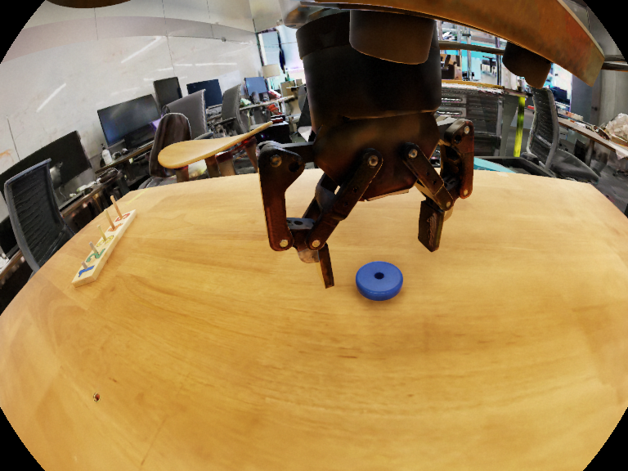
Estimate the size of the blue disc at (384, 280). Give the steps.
Actual span ~ 3.8 cm
Edge pixels: (354, 280), (403, 280)
Span in pixels = 403 - 354 = 49 px
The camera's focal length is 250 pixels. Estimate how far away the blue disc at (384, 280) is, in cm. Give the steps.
Distance = focal length * actual span / span in pixels = 250 * 3.8 / 49 = 19.4 cm
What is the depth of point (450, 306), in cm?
16.1
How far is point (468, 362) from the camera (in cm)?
12.2
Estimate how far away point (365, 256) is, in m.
0.225
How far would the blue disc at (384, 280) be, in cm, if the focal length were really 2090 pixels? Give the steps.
Distance = focal length * actual span / span in pixels = 2090 * 3.8 / 49 = 162.1 cm
